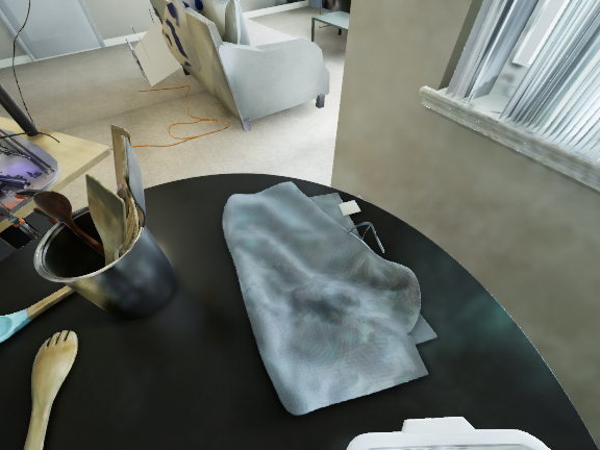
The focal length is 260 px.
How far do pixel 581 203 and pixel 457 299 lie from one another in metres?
0.345

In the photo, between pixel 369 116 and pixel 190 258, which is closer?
pixel 190 258

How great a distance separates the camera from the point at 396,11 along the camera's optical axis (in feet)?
2.337

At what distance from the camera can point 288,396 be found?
0.352 metres

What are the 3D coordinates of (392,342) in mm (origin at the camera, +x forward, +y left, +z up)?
(391, -130, -170)

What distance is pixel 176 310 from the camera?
1.468 feet

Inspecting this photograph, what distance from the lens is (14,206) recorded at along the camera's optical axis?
0.627 m

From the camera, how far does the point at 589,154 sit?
522 mm

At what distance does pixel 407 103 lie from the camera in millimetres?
797

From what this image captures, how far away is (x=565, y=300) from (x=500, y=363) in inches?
16.31

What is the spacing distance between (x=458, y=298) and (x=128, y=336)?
0.562m

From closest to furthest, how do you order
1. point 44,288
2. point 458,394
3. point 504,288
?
1. point 458,394
2. point 44,288
3. point 504,288

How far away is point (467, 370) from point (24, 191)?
1.032 metres

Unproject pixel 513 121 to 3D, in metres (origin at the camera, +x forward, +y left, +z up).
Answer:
(0.602, -0.453, 0.222)

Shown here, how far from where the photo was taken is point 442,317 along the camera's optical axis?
1.475ft

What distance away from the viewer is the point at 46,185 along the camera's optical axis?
682 mm

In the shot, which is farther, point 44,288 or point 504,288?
point 504,288
